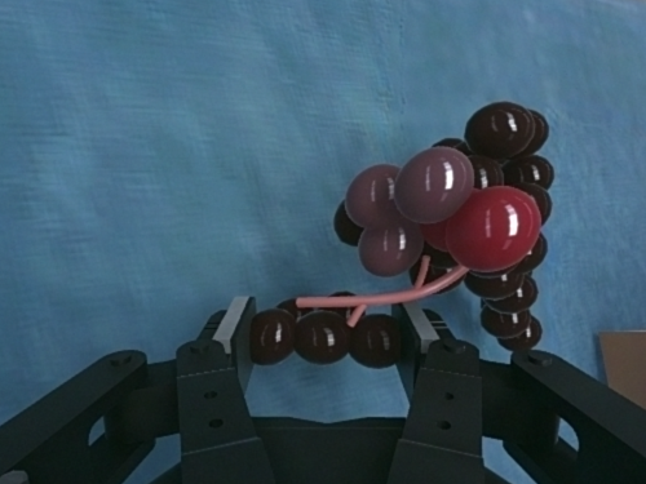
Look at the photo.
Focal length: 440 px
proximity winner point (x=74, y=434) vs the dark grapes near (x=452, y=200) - Point (x=74, y=434).
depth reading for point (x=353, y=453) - 7.6 centimeters.
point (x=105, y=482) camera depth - 9.3 centimeters.
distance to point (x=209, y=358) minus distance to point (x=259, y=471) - 4.7 centimeters.
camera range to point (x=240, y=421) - 7.5 centimeters.
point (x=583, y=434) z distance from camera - 8.7 centimeters.
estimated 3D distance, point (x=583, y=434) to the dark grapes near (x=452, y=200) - 5.4 centimeters.
